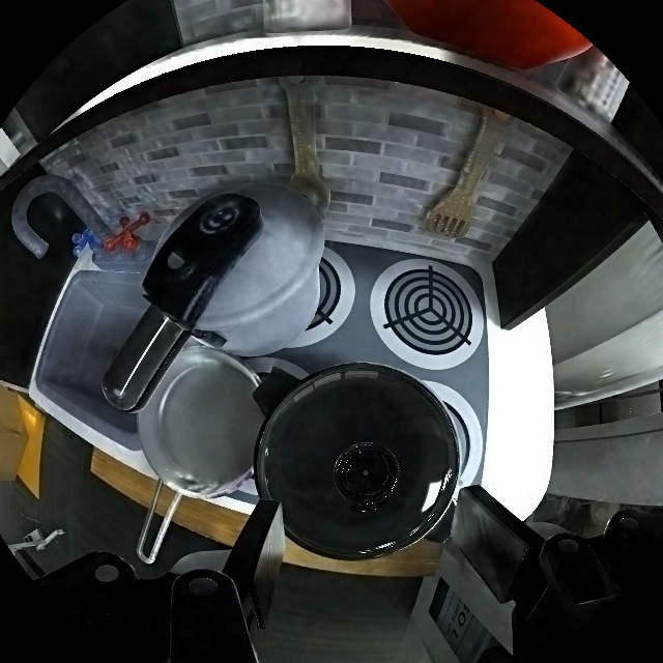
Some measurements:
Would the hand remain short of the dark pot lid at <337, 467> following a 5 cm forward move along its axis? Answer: no
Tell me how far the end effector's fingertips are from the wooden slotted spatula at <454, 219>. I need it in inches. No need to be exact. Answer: 9 in
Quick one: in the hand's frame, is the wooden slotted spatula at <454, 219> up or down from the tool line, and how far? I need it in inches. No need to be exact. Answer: 7 in up
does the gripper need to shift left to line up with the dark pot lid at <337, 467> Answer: yes
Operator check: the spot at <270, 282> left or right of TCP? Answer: left
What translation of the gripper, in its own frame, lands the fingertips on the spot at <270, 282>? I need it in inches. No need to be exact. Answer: 2 in to the left / 4 in up / 3 in forward
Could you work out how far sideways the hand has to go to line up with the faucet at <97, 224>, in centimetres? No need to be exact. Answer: 26 cm to the left
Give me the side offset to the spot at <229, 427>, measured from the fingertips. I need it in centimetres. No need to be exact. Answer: 10 cm to the left
